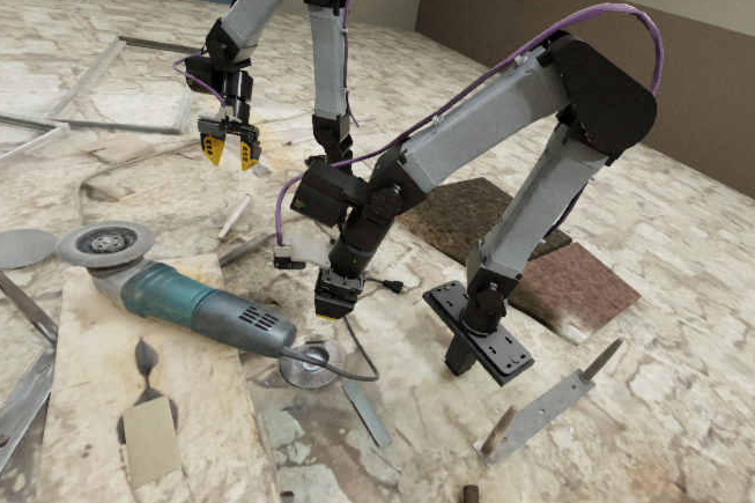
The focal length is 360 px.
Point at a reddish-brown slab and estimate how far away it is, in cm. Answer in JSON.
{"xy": [585, 300], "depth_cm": 91.6}
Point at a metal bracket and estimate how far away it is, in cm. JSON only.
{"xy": [580, 381], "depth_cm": 73.1}
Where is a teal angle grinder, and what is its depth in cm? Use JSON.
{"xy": [249, 332], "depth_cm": 43.0}
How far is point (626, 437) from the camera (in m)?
0.661
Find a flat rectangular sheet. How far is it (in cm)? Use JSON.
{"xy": [152, 458], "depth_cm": 35.2}
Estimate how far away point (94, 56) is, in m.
1.393
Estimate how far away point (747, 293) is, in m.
1.167
